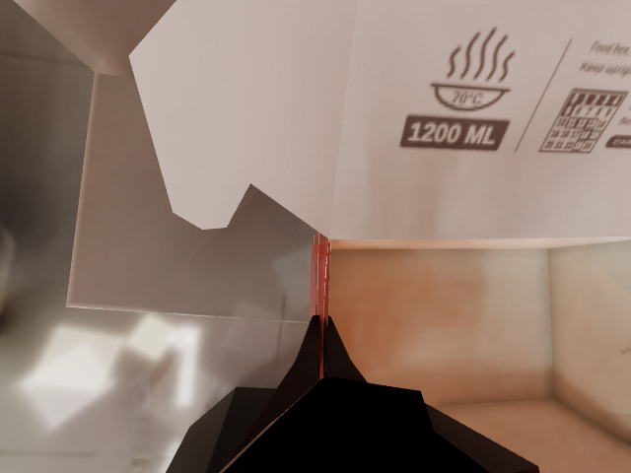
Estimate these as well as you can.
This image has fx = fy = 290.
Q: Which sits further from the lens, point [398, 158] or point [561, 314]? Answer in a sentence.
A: Point [561, 314], it's more distant.
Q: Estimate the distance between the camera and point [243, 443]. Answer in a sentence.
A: The camera is 2.6 in from point [243, 443].
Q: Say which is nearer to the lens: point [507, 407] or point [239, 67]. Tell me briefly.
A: Should be point [239, 67].
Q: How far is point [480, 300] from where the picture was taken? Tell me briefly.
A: Maybe 7.8 in.
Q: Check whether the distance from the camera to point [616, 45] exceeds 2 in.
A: Yes
